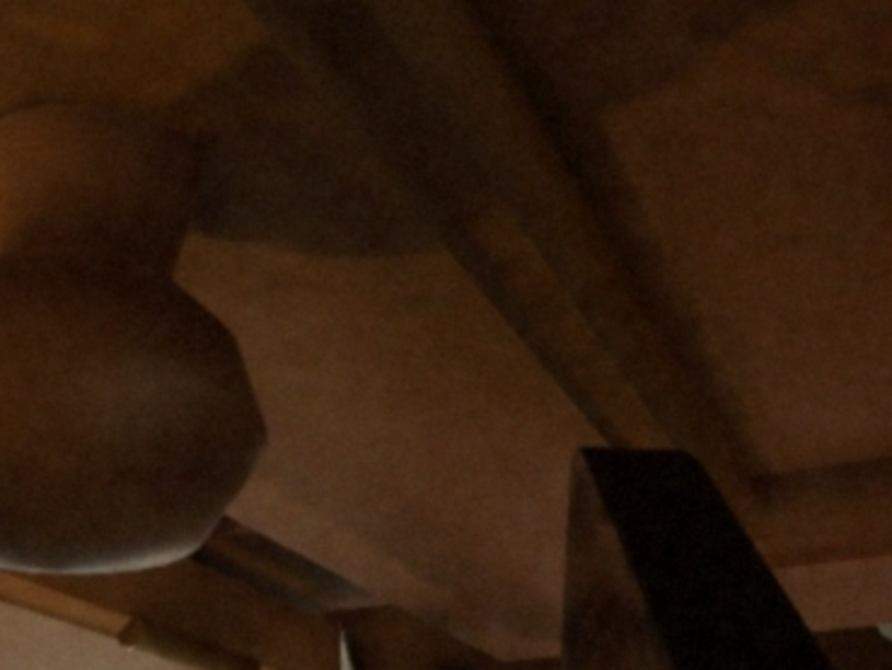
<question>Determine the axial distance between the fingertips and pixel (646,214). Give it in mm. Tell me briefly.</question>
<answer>46 mm in the pointing direction.</answer>
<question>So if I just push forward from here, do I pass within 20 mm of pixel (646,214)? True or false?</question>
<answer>False</answer>
